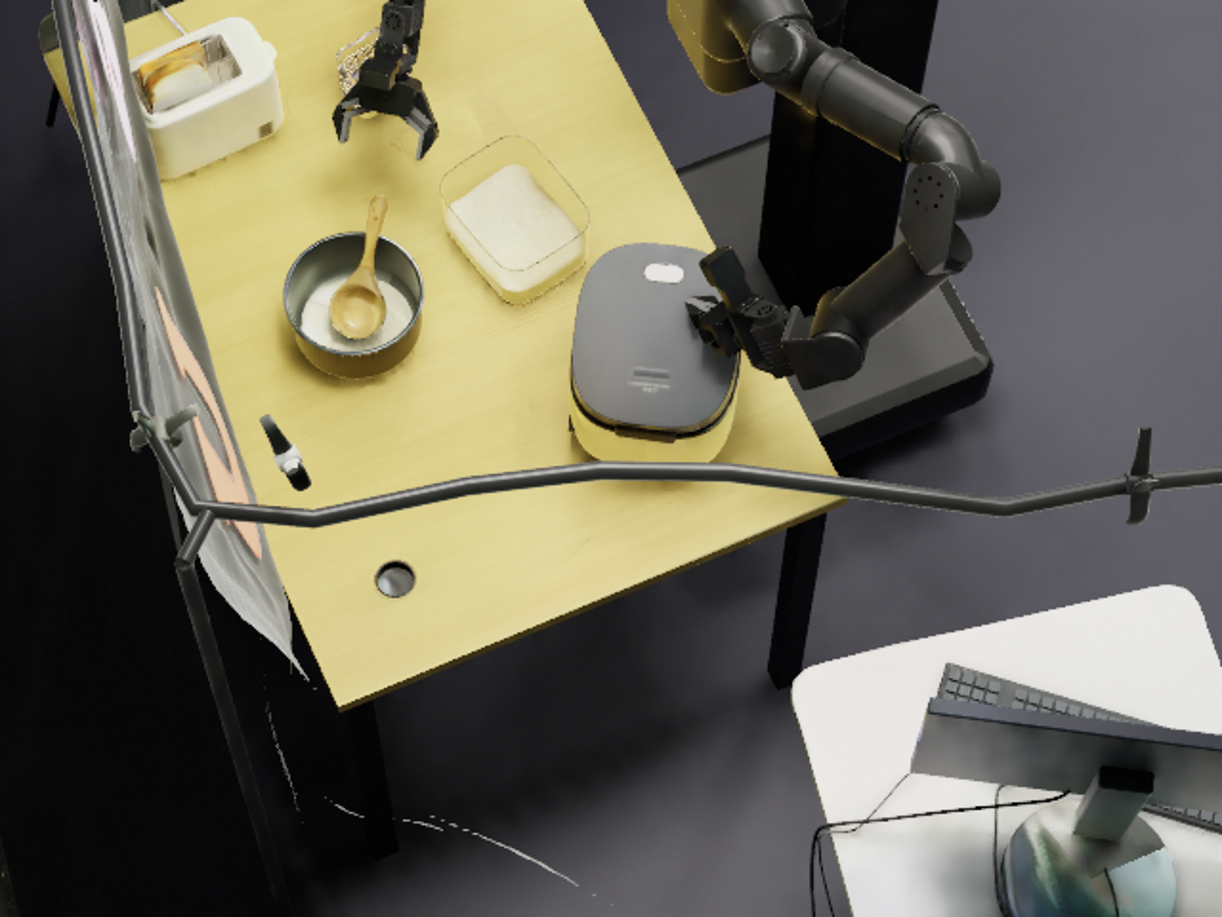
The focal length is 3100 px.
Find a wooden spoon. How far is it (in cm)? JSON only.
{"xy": [350, 314], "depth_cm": 456.1}
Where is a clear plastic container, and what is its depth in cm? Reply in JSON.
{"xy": [503, 281], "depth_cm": 453.1}
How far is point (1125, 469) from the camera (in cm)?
530.1
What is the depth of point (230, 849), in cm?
499.6
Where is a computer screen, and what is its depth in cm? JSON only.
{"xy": [1133, 765], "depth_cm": 392.3}
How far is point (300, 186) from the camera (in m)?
4.682
